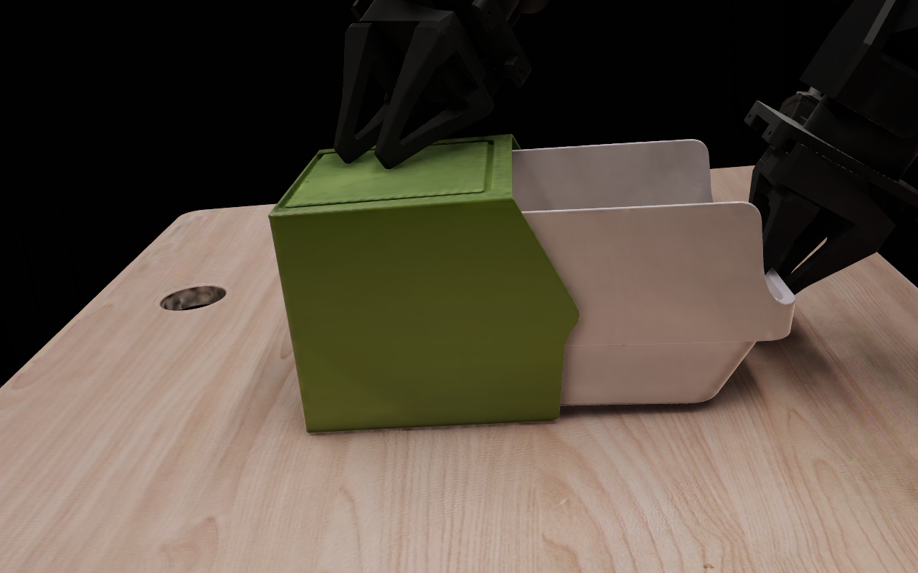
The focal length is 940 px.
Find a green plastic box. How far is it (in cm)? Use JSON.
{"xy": [394, 304], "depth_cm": 48.1}
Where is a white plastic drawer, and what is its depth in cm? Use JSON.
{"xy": [650, 262], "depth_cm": 46.6}
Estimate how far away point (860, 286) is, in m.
0.633
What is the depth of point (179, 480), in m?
0.484
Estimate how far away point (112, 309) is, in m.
0.722
